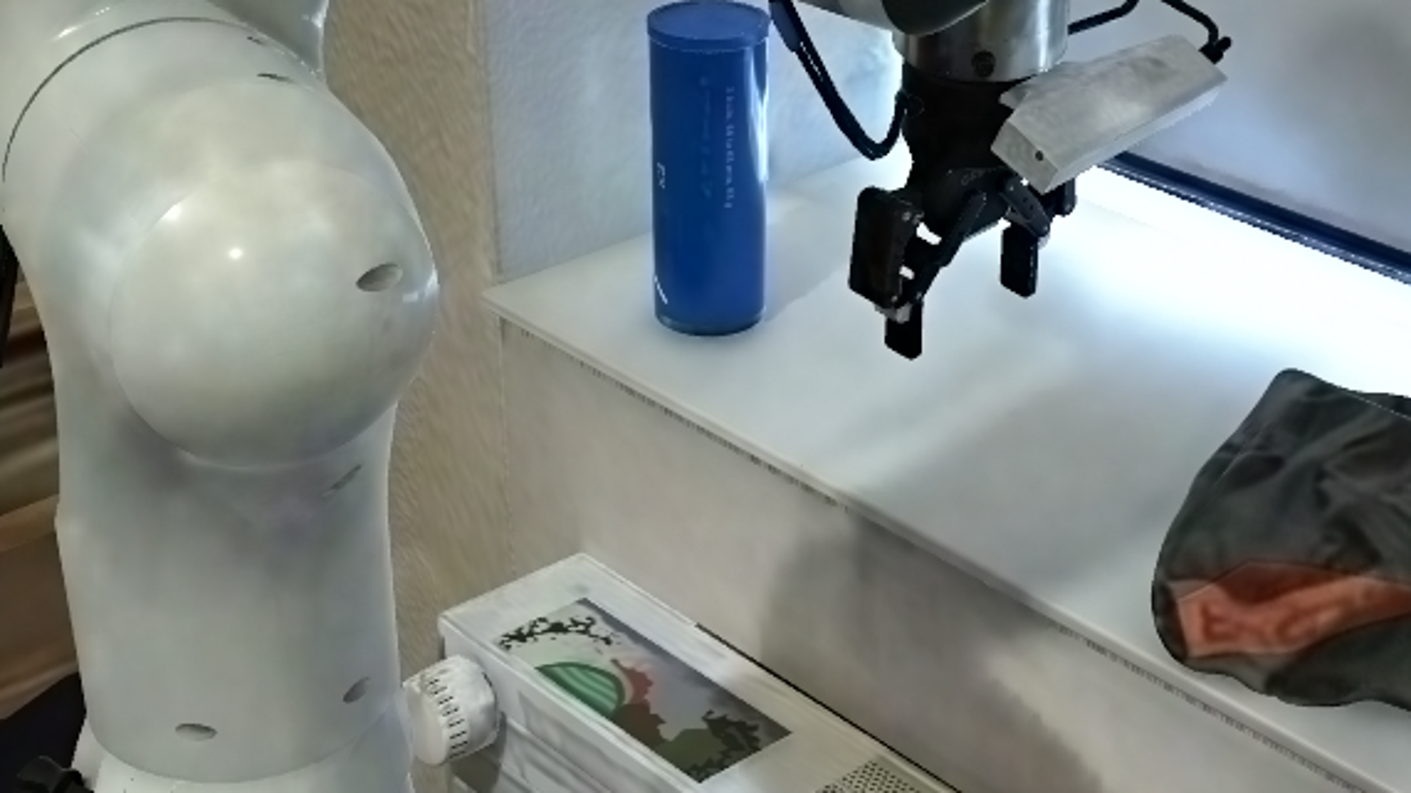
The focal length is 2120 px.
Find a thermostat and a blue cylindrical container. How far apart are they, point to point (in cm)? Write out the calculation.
Thermostat: at (450, 720), depth ≈ 134.6 cm
Blue cylindrical container: at (685, 144), depth ≈ 132.5 cm
Difference in the image plane ≈ 39.3 cm
Depth difference = 134.6 - 132.5 = 2.1 cm
Total distance = √(difference in the image plane² + depth difference²) = √(39.3² + 2.1²) = 39.4 cm
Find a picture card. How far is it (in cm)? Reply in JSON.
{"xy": [572, 648], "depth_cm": 136.9}
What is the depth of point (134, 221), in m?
0.569
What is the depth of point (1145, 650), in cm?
108.6
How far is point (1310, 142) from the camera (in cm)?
143.4
